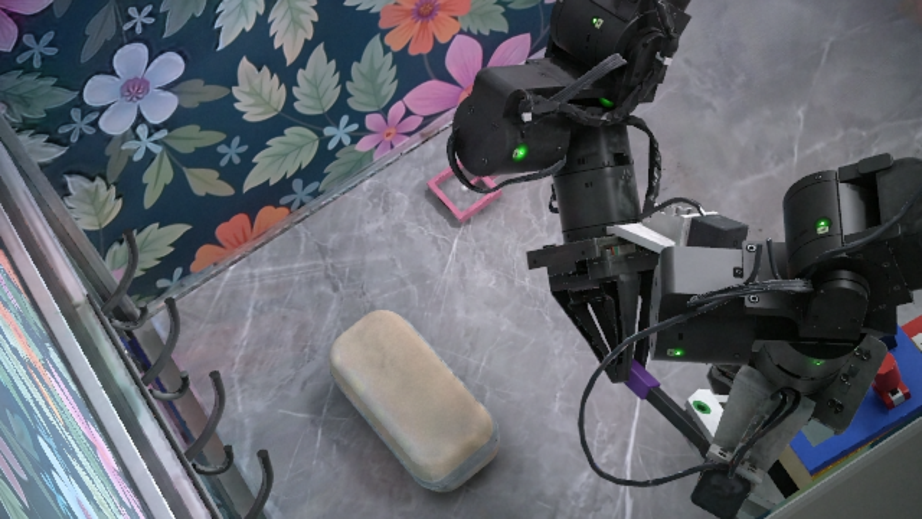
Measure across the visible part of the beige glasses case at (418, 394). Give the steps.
Actual size: about 7.6 cm
Endpoints: (376, 431), (450, 368)
Apparent size = sqrt((450 - 376)^2 + (431 - 368)^2) = 97 px
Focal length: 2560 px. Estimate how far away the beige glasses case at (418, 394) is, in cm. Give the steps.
Depth = focal length * actual size / apparent size = 2560 * 7.6 / 97 = 200.6 cm
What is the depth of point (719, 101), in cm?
213.5
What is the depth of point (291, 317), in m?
2.140
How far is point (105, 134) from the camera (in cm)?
214.9
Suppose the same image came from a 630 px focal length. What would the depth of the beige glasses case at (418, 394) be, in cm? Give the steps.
Depth = focal length * actual size / apparent size = 630 * 7.6 / 97 = 49.4 cm
